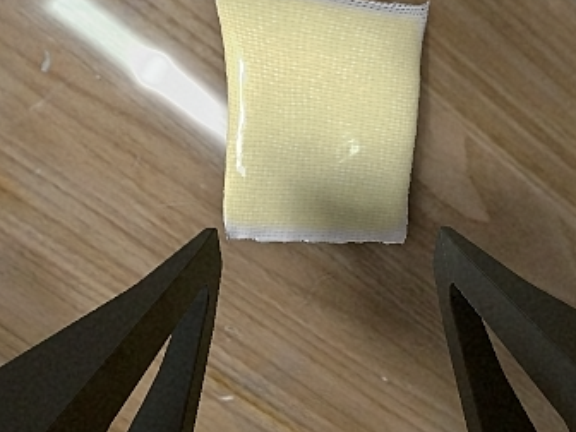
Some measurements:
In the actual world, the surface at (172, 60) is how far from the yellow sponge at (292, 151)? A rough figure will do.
6 cm.
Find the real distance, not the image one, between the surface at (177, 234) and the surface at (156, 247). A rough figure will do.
1 cm.
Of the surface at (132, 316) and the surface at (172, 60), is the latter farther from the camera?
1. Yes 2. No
1
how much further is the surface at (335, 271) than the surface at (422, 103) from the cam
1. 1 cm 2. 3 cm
2
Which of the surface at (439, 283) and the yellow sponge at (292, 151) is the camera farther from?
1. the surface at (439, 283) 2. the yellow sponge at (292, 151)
2
